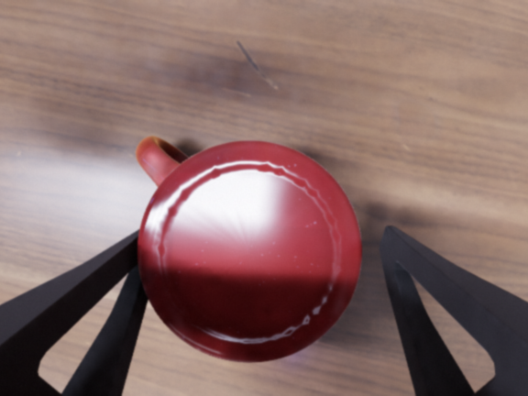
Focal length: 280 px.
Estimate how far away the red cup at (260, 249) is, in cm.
10.0
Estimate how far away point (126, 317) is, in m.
0.099
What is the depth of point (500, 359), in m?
0.061
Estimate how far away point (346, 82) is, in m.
0.175
